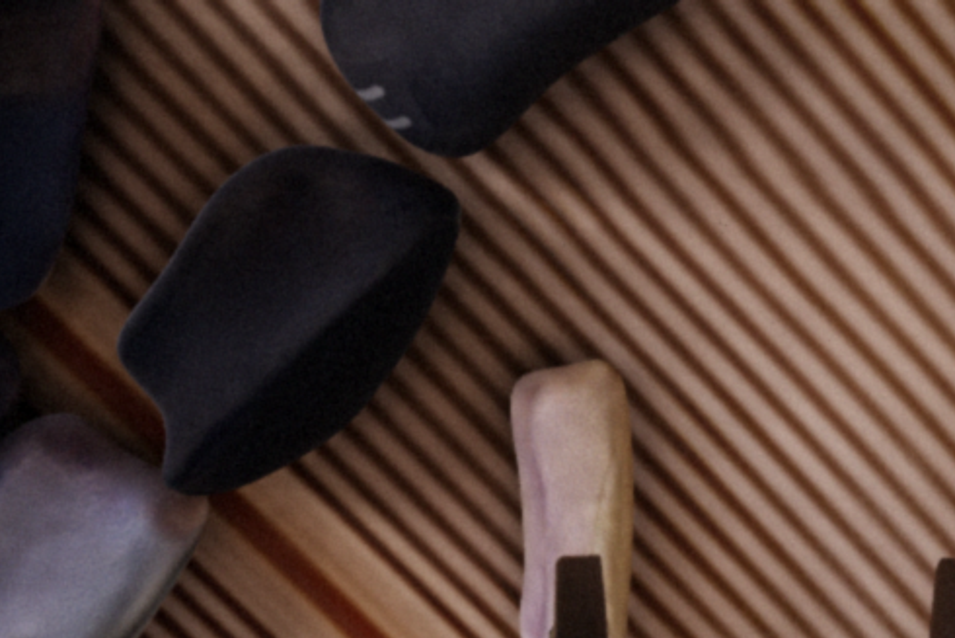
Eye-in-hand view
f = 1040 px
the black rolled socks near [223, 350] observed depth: 21.1 cm
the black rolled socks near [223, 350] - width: 5.0 cm
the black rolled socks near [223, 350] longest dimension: 8.3 cm
